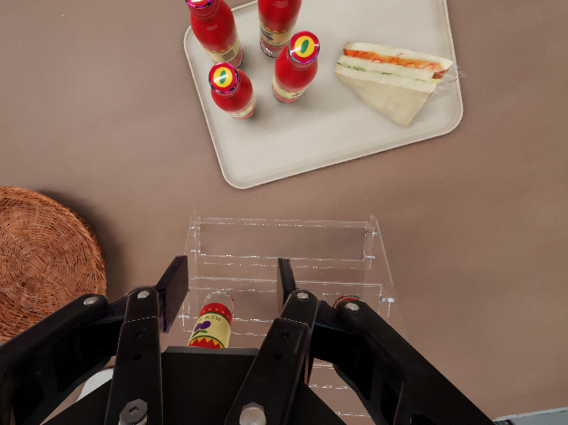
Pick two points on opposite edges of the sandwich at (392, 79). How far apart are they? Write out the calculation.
Physical span ≈ 9.0 cm
Edges: (374, 108), (412, 50)
Span in pixels = √((412 - 374)² + (108 - 50)²) = 69 px
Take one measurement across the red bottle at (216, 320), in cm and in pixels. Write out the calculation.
Physical span ≈ 4.6 cm
Edges: (198, 317), (231, 323)
Span in pixels = √((231 - 198)² + (323 - 317)²) = 34 px
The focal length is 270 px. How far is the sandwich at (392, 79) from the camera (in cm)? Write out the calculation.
Depth = focal length × physical span / span in pixels = 270 × 9.0 / 69 = 35.2 cm
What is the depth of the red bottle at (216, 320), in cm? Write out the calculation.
Depth = focal length × physical span / span in pixels = 270 × 4.6 / 34 = 36.5 cm
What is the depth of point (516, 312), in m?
0.468
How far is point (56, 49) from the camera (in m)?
0.434
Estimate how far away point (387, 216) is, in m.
0.451
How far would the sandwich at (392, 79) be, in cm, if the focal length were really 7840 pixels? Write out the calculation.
Depth = focal length × physical span / span in pixels = 7840 × 9.0 / 69 = 1022.6 cm
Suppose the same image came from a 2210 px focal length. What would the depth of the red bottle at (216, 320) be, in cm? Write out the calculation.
Depth = focal length × physical span / span in pixels = 2210 × 4.6 / 34 = 299.0 cm
